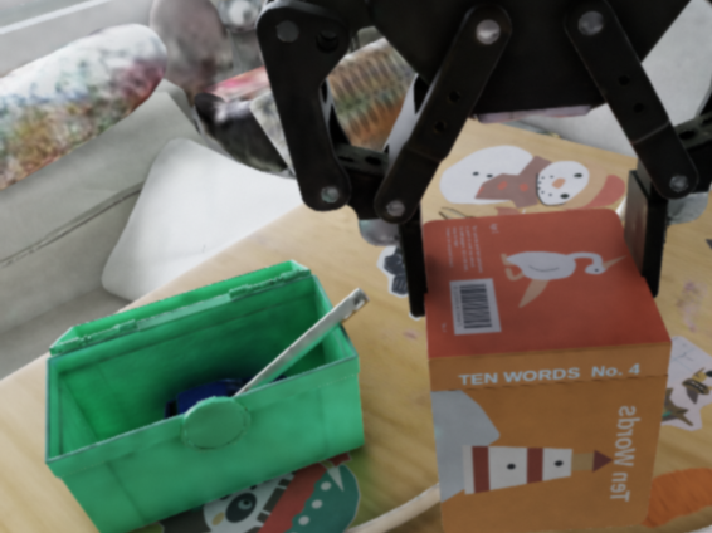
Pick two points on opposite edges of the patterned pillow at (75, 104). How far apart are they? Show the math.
Real size ≈ 19.7 cm
Edges: (48, 55), (93, 138)
Apparent size = √((93 - 48)² + (138 - 55)²) = 94 px
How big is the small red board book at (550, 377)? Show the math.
Real size ≈ 10.8 cm
Edges: (540, 212), (560, 530)
Apparent size = √((560 - 540)² + (530 - 212)²) = 319 px
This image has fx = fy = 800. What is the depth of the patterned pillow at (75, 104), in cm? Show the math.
Depth = focal length · real size / apparent size = 800 · 19.7 / 94 = 167.7 cm
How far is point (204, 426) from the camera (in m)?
0.35
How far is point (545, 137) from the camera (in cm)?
65.7
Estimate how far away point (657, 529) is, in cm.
34.1
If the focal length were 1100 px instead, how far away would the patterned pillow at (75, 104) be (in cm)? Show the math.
Depth = focal length · real size / apparent size = 1100 · 19.7 / 94 = 230.5 cm
